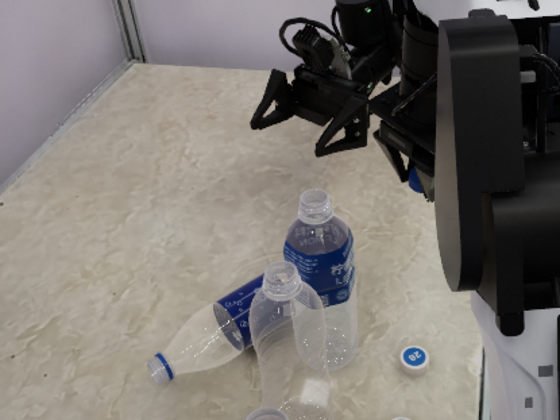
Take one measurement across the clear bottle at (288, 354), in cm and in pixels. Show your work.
Real size ≈ 5.8 cm
Edges: (257, 359), (326, 349)
Apparent size = √((326 − 257)² + (359 − 349)²) = 70 px
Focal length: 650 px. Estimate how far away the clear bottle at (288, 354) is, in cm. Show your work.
Distance from the camera = focal length × real size ÷ apparent size = 650 × 5.8 ÷ 70 = 53.9 cm
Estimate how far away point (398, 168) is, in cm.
64.1
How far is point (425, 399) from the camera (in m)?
0.640
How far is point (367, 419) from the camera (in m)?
0.625
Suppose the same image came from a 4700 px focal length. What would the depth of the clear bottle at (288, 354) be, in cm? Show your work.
Distance from the camera = focal length × real size ÷ apparent size = 4700 × 5.8 ÷ 70 = 389.4 cm
